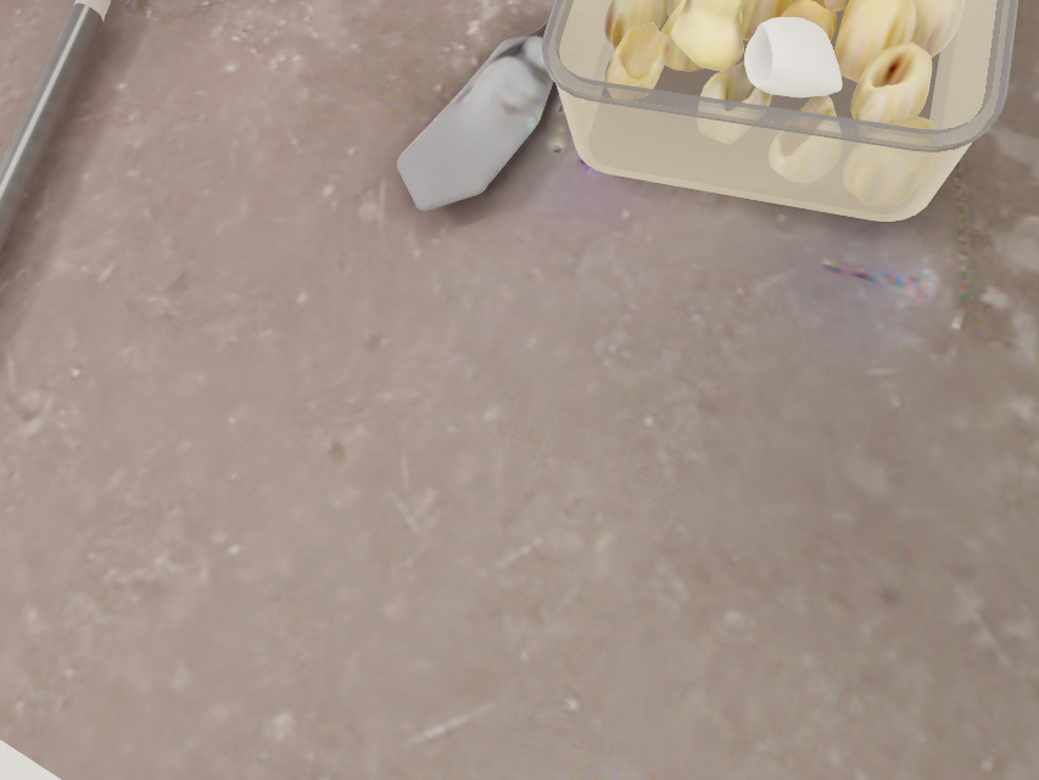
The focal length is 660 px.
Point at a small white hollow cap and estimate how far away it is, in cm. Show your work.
Location: (794, 48)
Opposite edges: (744, 57), (835, 57)
Size in pixels = 835 - 744 = 91 px
Physical size ≈ 1.1 cm
Depth = focal length · physical size / size in pixels = 660 · 1.1 / 91 = 8.0 cm
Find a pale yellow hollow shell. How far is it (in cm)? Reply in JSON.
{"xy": [640, 68], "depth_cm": 8.9}
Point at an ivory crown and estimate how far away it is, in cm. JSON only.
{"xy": [699, 33], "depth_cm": 8.1}
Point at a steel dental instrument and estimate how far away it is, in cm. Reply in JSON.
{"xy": [46, 111], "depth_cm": 10.3}
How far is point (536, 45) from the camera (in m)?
0.09
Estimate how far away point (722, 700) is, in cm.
7.2
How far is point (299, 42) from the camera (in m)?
0.11
